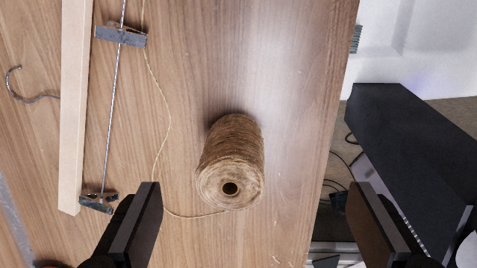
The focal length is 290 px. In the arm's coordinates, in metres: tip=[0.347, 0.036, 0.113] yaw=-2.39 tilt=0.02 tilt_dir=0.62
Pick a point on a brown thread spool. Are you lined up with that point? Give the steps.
Brown thread spool: at (226, 166)
Going straight down, the gripper lands at: (251, 60)
Error right in the picture ≈ -0.022 m
Error up in the picture ≈ -0.072 m
Picture right, in the arm's axes = (cos(yaw), sin(yaw)) = (cos(-2.39), sin(-2.39)) = (-0.731, -0.683)
Picture up, in the arm's axes = (-sin(yaw), cos(yaw)) = (0.683, -0.731)
Move = error right * picture right + error up * picture up = -0.022 * (-0.731, -0.683) + (-0.072) * (0.683, -0.731) = (-0.033, 0.068) m
Target = tip + move = (0.347, 0.036) + (-0.033, 0.068) = (0.314, 0.104) m
Distance to move = sqrt((-0.033)^2 + 0.068^2) = 0.076 m
Lined up (within 0.02 m)? 0.076 >= 0.02, so no
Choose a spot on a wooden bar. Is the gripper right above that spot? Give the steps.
Wooden bar: at (74, 75)
Going straight down, the gripper lands at: (251, 60)
Error right in the picture ≈ -0.198 m
Error up in the picture ≈ -0.014 m
Picture right, in the arm's axes = (cos(yaw), sin(yaw)) = (cos(-2.39), sin(-2.39)) = (-0.731, -0.683)
Picture up, in the arm's axes = (-sin(yaw), cos(yaw)) = (0.683, -0.731)
Move = error right * picture right + error up * picture up = -0.198 * (-0.731, -0.683) + (-0.014) * (0.683, -0.731) = (0.135, 0.145) m
Target = tip + move = (0.347, 0.036) + (0.135, 0.145) = (0.482, 0.181) m
Distance to move = sqrt(0.135^2 + 0.145^2) = 0.198 m
Lined up (within 0.02 m)? 0.198 >= 0.02, so no
